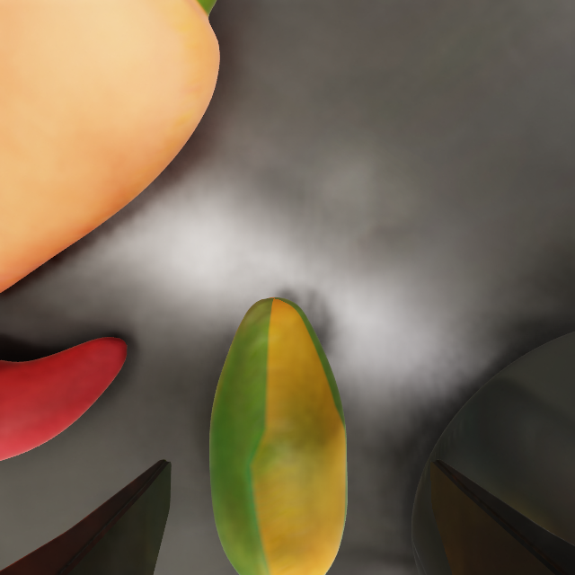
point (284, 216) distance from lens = 10.5 cm
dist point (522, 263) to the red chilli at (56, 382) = 15.9 cm
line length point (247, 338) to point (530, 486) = 9.4 cm
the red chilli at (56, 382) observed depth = 8.9 cm
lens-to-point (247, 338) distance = 8.7 cm
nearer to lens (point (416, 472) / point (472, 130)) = point (472, 130)
